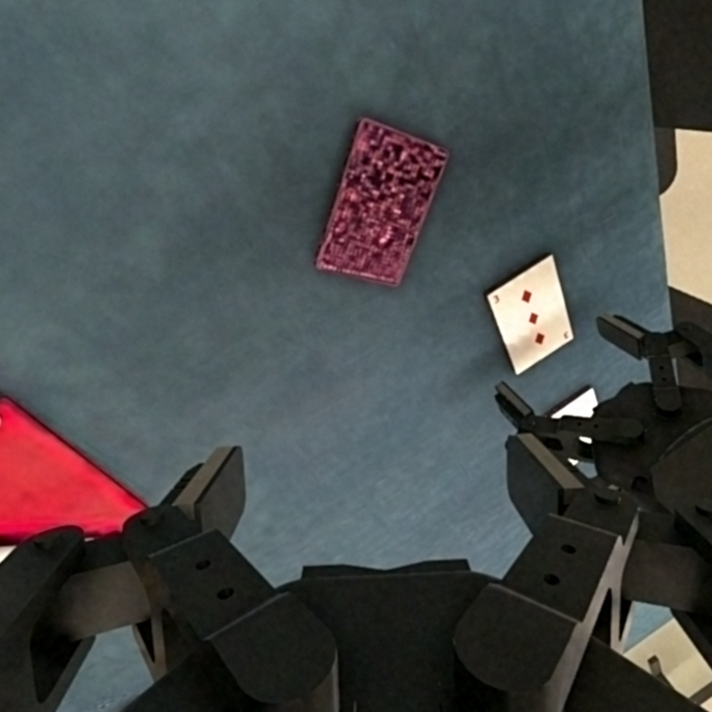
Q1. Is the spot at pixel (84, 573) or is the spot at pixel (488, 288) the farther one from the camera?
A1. the spot at pixel (488, 288)

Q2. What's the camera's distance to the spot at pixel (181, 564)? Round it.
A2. about 8 cm

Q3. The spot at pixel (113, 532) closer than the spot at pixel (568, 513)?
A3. no

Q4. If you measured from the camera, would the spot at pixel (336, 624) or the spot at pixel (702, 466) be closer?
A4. the spot at pixel (336, 624)

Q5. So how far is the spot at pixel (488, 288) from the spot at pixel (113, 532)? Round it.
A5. about 32 cm

